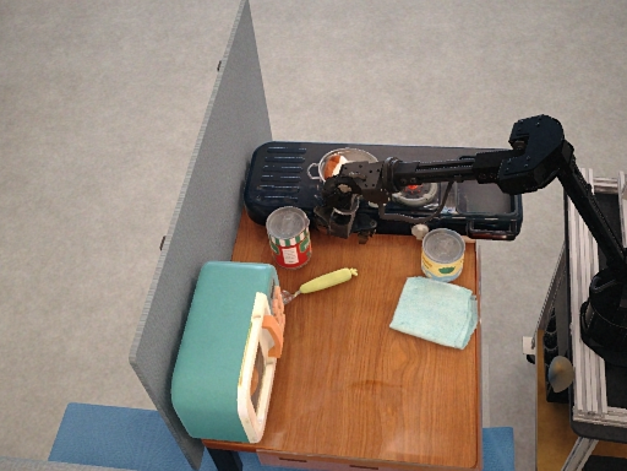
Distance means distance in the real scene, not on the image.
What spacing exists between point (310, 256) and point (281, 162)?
0.190m

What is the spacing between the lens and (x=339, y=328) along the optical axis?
1.123m

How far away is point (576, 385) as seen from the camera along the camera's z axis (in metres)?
1.034

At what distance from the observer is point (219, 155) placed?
113.7 cm

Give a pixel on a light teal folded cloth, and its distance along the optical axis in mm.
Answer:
(453, 318), 1109 mm

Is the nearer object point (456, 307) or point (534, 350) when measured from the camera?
point (456, 307)

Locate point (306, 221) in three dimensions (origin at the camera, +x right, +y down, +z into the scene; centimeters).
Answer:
(-1.1, -2.2, 115.4)

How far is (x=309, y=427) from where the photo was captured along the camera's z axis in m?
1.029

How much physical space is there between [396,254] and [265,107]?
441 millimetres

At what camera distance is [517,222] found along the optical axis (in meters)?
1.172

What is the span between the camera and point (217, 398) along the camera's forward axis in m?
0.910

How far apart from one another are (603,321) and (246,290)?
0.500m

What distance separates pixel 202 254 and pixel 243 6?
1.466 ft

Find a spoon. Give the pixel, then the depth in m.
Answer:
(343, 274), 1.165 m

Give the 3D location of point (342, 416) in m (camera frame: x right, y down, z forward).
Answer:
(0.041, 0.258, 1.035)

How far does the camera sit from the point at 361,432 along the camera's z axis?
3.340 feet

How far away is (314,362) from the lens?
3.578 feet

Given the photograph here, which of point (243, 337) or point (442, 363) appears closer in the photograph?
point (243, 337)

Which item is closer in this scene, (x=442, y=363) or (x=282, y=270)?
(x=442, y=363)
